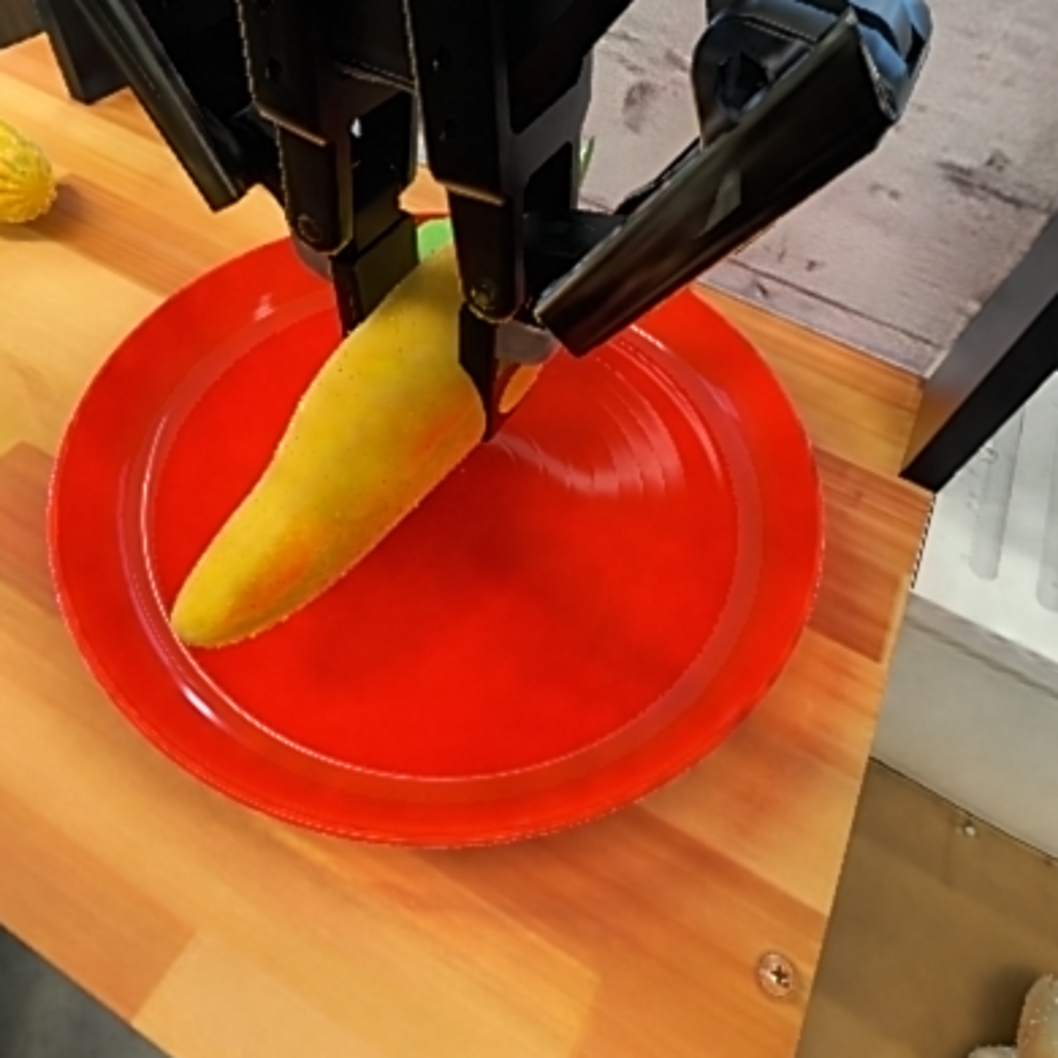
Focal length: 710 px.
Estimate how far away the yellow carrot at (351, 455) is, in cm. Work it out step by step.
True size ≈ 2.9 cm
Edge pixels: (295, 415), (417, 501)
Size in the image = √((417 − 295)² + (501 − 415)²) = 149 px
Depth = focal length × true size ÷ size in the image = 710 × 2.9 ÷ 149 = 13.8 cm
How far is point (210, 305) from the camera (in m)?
0.201
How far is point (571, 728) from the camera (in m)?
0.155
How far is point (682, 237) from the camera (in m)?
0.092
